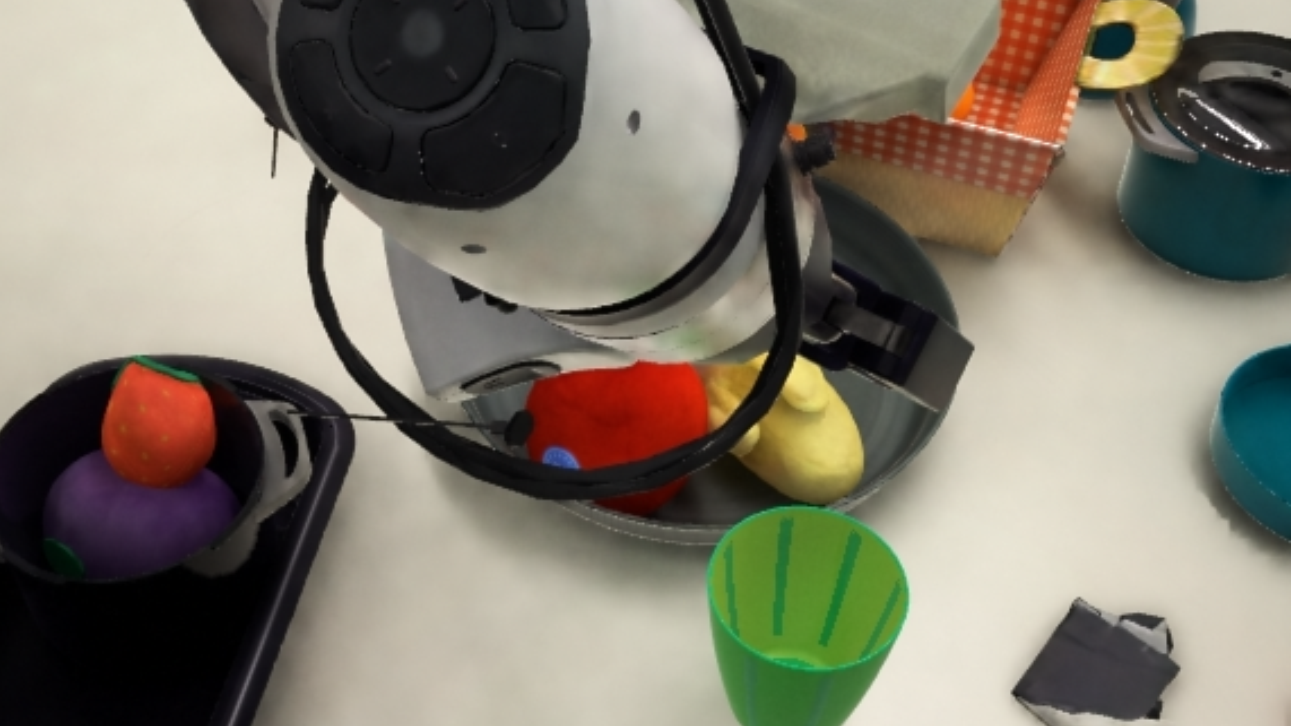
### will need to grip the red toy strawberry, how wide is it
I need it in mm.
It measures about 46 mm.

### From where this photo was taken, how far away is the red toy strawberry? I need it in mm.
I'd say 687 mm.

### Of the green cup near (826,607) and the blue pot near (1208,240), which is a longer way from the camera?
The blue pot is farther.

